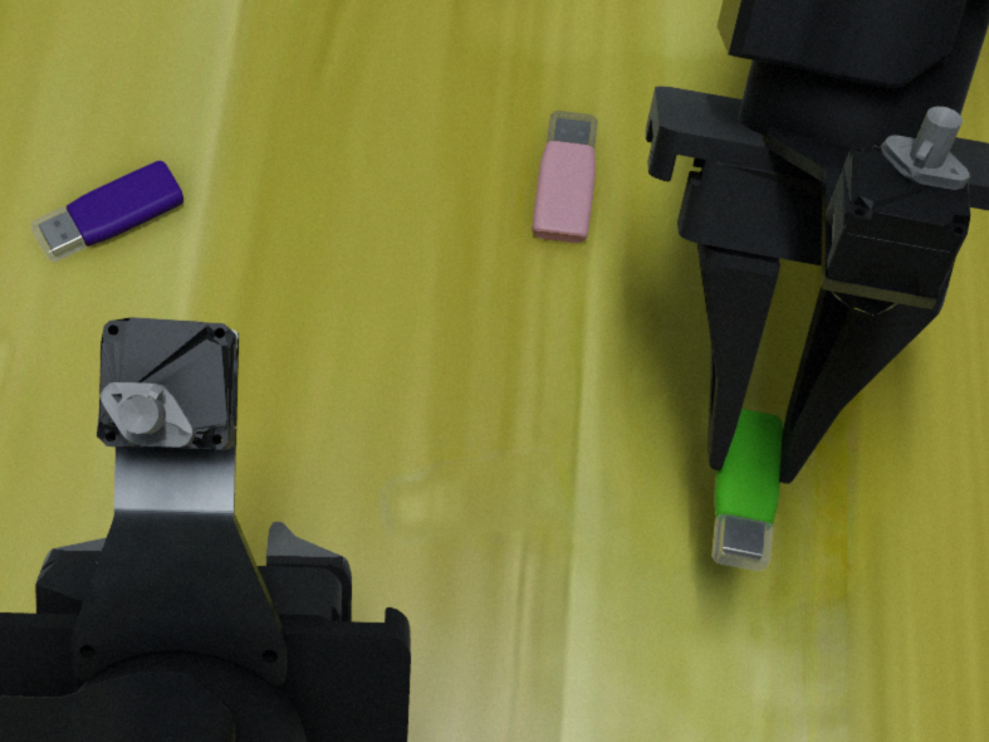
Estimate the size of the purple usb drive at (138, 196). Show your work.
Physical size ≈ 4.0 cm
Edge pixels: (75, 226), (175, 179)
Size in the image = √((175 − 75)² + (226 − 179)²) = 110 px
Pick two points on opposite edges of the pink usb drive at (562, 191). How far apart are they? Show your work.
Physical size ≈ 2.1 cm
Edge pixels: (536, 188), (593, 195)
Size in the image = √((593 − 536)² + (195 − 188)²) = 57 px
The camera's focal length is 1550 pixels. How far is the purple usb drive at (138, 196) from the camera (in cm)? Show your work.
Distance = focal length × physical size / size in the image = 1550 × 4.0 / 110 = 56.4 cm
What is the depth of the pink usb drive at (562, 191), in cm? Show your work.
Distance = focal length × physical size / size in the image = 1550 × 2.1 / 57 = 57.1 cm
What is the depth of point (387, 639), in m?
0.34
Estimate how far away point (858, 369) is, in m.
0.42
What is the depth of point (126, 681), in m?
0.32
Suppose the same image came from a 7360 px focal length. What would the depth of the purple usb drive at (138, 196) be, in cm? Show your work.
Distance = focal length × physical size / size in the image = 7360 × 4.0 / 110 = 267.6 cm
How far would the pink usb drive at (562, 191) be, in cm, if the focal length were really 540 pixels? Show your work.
Distance = focal length × physical size / size in the image = 540 × 2.1 / 57 = 19.9 cm
